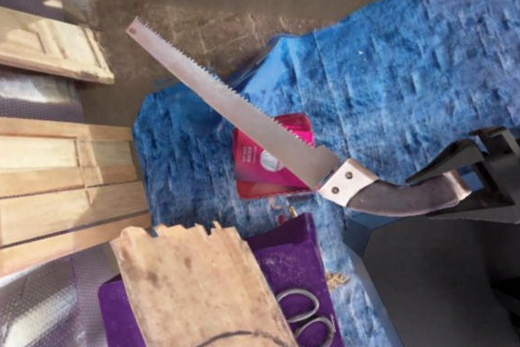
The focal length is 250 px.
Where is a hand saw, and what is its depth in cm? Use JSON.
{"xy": [279, 148], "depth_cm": 36.5}
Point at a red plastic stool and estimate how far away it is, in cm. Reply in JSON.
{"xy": [250, 191], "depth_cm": 75.1}
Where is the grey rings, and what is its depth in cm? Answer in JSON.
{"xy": [302, 327], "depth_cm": 44.3}
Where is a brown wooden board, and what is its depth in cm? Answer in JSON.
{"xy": [228, 322], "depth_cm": 40.7}
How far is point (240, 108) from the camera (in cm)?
38.3
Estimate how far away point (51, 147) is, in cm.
81.7
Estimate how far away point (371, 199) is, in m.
0.326
